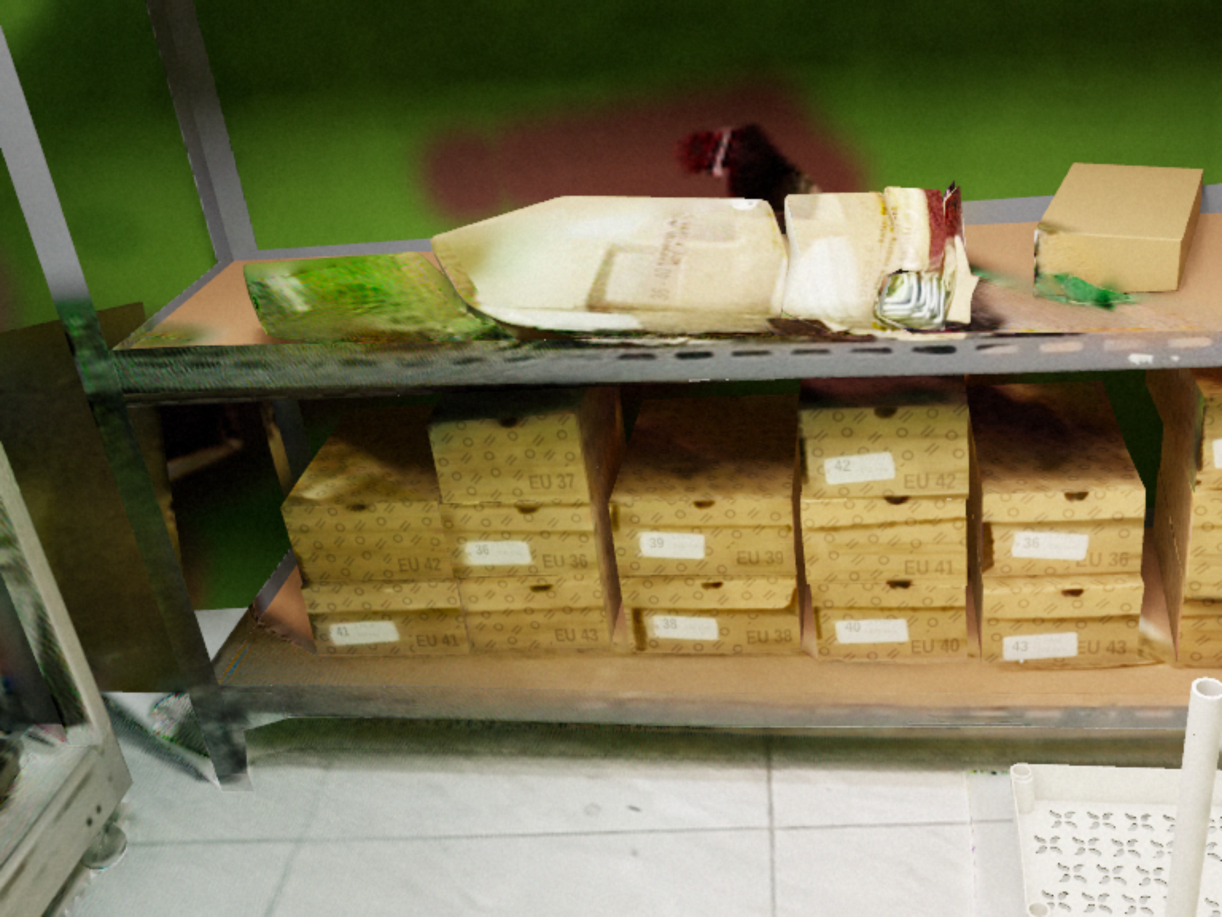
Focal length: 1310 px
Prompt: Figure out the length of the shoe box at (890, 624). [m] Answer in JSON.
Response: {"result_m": 0.15}

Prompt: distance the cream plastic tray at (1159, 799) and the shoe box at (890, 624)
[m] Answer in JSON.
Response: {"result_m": 0.31}

